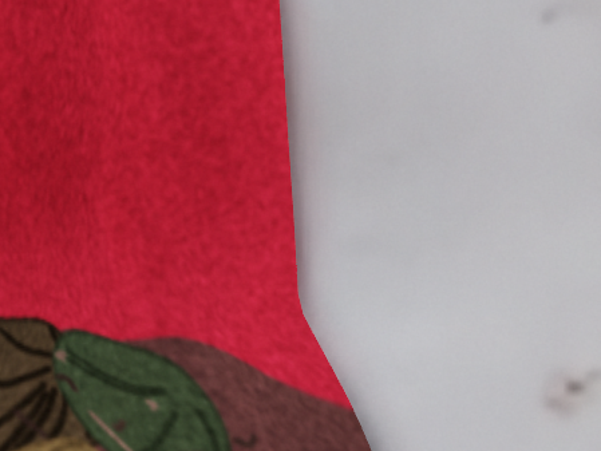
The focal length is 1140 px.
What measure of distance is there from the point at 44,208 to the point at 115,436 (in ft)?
0.131

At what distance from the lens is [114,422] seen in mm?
190

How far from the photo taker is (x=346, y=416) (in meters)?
0.190

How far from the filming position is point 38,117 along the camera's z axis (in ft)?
0.619

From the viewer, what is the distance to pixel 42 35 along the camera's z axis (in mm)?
187

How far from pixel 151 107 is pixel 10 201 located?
0.028 metres

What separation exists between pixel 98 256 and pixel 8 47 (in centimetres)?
3.7

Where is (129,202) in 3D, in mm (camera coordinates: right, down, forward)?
(-28, -4, 189)

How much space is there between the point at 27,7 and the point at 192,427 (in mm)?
75

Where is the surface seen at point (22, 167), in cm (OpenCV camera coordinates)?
(-4.6, -1.0, 18.8)

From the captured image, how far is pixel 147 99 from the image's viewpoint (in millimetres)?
189

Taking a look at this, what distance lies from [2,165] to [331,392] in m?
0.066

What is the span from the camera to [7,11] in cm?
18.8

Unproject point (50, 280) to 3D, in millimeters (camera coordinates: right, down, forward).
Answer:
(-41, 9, 188)

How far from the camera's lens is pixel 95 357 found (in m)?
0.188

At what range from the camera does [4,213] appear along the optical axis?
0.614ft

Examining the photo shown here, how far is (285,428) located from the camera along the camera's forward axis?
0.191 metres
